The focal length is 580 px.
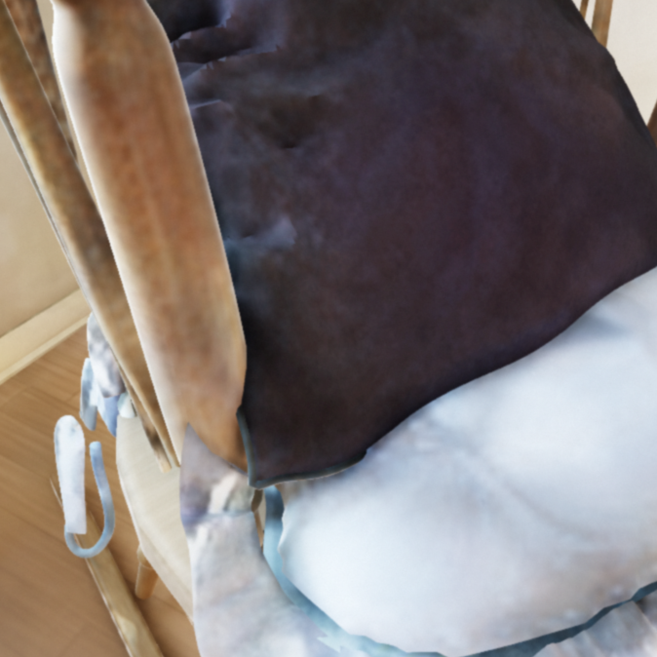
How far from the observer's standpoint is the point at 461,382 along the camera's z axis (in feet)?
0.88

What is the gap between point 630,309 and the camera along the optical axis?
1.058ft

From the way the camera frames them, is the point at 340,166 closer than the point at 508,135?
Yes

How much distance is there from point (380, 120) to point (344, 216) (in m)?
0.05

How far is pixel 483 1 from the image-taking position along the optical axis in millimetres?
286

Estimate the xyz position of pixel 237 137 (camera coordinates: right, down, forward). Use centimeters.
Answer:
(-3.6, -7.5, 22.8)

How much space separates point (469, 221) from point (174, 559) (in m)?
0.22

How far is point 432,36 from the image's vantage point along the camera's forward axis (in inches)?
10.47

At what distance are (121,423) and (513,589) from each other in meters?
0.27

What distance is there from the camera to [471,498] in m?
0.22

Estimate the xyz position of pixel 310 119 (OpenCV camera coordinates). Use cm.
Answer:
(-0.8, -9.0, 25.0)

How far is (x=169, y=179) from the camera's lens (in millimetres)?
159

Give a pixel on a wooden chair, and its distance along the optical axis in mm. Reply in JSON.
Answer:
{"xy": [137, 273], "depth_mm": 175}

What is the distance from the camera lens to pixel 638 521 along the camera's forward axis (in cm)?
23.2

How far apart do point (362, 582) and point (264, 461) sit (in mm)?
56

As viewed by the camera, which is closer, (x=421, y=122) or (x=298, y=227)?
(x=298, y=227)

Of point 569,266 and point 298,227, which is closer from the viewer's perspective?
point 298,227

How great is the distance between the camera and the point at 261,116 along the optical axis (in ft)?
0.80
